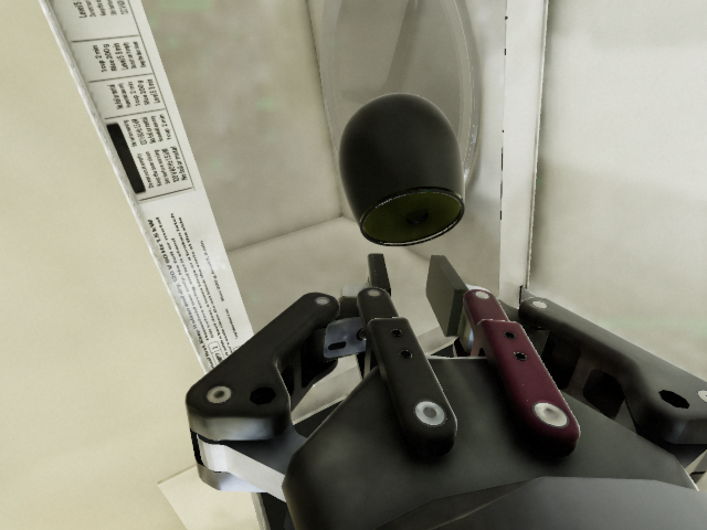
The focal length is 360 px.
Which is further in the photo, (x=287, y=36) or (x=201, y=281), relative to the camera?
(x=287, y=36)

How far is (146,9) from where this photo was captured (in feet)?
1.37

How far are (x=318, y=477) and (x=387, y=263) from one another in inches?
14.85

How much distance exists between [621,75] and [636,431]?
0.827 feet

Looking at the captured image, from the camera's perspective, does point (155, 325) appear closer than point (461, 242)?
No

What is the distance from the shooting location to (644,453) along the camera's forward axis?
0.252 feet

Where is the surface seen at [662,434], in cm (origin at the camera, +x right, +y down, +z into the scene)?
(7.3, 4.0, 8.6)

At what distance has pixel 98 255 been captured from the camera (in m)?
0.63

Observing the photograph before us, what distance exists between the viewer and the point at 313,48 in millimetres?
509

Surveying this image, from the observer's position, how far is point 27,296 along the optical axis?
601 mm

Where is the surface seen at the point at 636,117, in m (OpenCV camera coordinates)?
(0.189, -0.099, 0.243)

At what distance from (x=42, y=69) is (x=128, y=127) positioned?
1.710 ft

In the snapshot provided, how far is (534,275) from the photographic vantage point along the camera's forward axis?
1.197ft

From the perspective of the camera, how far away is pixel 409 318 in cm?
33.5

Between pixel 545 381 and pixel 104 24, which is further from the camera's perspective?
pixel 104 24

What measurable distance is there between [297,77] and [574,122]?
37.6 cm

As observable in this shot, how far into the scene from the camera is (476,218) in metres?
0.34

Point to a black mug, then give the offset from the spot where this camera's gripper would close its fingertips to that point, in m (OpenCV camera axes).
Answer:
(404, 167), offset (0.012, -0.073, 0.085)
